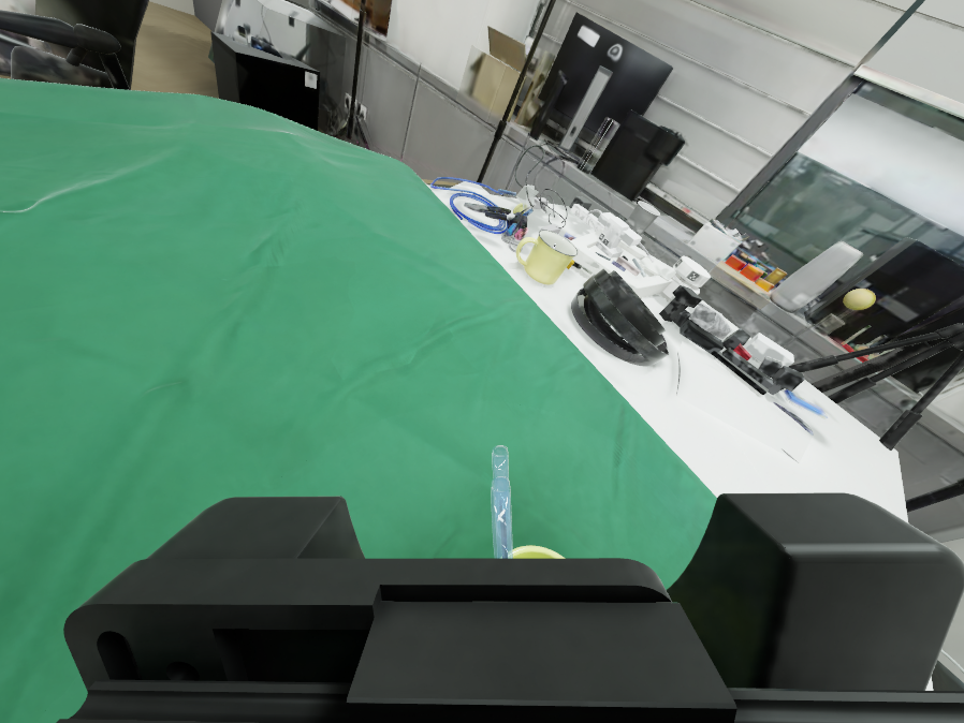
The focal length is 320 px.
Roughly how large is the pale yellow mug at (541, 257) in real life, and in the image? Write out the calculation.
Actual span ~ 12.0 cm
Endpoints: (528, 274), (559, 234)
Span in pixels = sqrt((559 - 528)**2 + (274 - 234)**2) = 51 px
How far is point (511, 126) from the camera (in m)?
1.684
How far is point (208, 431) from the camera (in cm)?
26.4
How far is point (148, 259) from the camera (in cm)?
34.6
